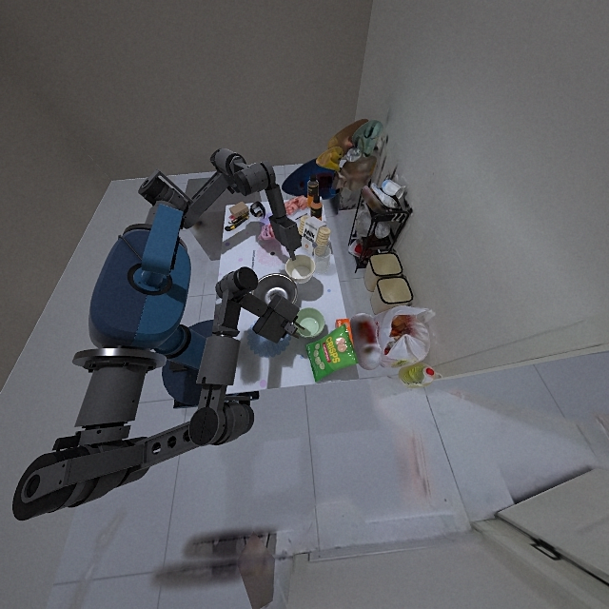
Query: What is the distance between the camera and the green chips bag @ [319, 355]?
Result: 698 mm, roughly.
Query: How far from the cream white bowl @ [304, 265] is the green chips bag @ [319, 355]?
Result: My estimate is 365 mm.
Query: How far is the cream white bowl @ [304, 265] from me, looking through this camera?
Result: I'd estimate 826 mm.
